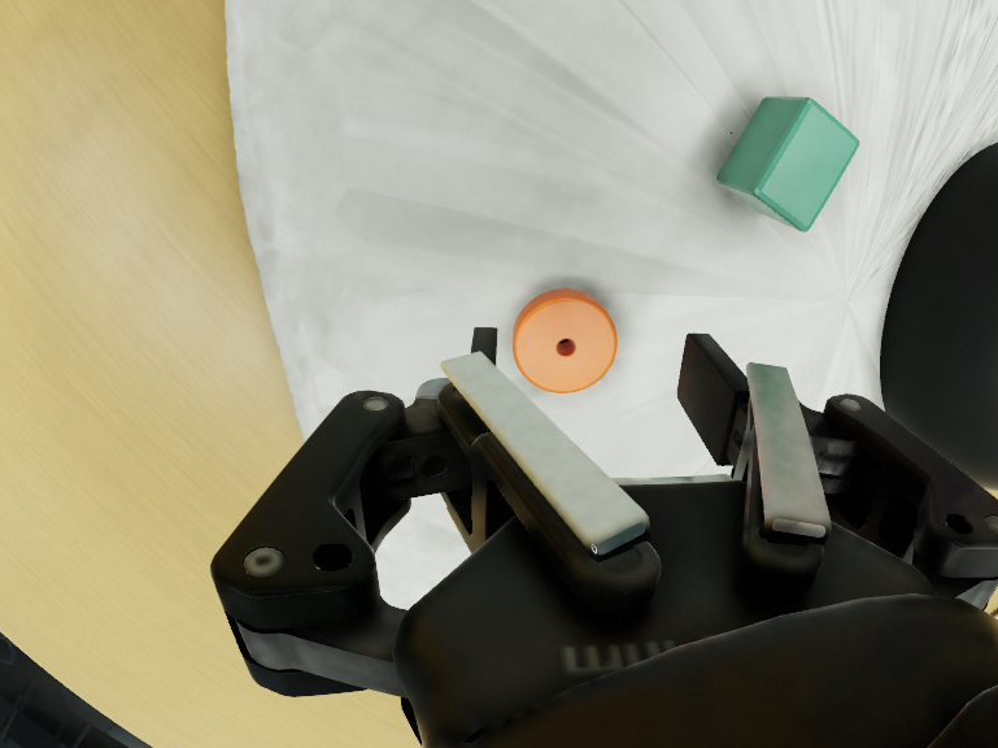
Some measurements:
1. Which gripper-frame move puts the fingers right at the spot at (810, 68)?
right: 83 mm, then up: 92 mm, then forward: 37 mm
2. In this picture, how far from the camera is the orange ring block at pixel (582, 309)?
191 mm
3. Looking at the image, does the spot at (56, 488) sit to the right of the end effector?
no
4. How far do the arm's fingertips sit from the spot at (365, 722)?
296 mm
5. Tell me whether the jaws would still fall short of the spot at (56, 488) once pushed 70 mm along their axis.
no
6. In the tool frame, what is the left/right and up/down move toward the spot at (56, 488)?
left: 263 mm, then down: 94 mm
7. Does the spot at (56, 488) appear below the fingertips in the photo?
yes
